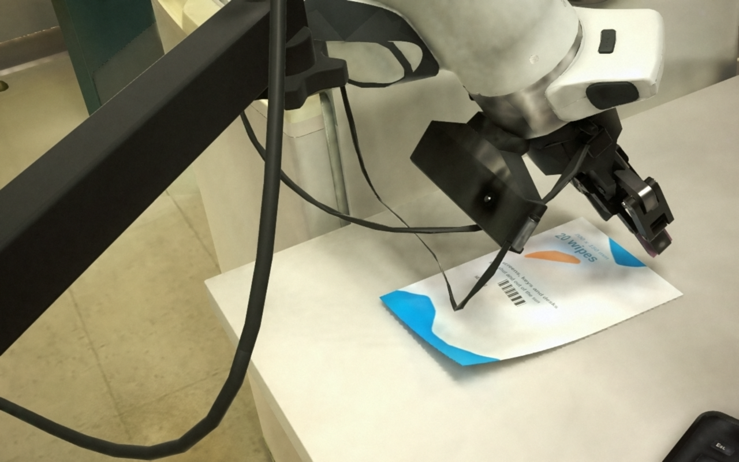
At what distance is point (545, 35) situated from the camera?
24.05 inches

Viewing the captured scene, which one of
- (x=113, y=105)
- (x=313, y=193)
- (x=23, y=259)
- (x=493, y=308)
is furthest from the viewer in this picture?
(x=313, y=193)

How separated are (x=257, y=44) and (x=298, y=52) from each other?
2.4 cm

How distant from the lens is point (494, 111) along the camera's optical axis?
2.145 ft

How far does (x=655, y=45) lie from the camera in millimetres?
622

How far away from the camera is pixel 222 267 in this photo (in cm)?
142.3

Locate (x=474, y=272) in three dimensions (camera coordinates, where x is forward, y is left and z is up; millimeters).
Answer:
(814, -87, -35)

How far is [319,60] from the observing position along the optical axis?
14.68 inches

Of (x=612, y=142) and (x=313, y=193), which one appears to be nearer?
(x=612, y=142)

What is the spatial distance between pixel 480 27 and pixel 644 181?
182mm

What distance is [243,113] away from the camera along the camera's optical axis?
666 mm

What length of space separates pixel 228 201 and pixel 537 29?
640mm

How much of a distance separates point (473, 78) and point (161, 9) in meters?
0.632

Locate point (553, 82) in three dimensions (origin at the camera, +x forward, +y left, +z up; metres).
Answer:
(0.627, -0.118, 0.095)

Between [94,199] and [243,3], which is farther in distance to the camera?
[243,3]

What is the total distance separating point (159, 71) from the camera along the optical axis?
0.316 meters

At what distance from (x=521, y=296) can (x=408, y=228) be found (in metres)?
0.148

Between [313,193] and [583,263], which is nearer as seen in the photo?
[583,263]

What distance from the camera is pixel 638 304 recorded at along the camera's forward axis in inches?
29.95

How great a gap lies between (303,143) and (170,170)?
0.571 m

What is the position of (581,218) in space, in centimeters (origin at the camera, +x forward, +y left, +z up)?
(86.2, -18.7, 1.1)

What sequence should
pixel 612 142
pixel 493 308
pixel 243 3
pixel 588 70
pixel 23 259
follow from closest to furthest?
pixel 23 259 < pixel 243 3 < pixel 588 70 < pixel 612 142 < pixel 493 308

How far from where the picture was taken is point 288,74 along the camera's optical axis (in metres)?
0.365
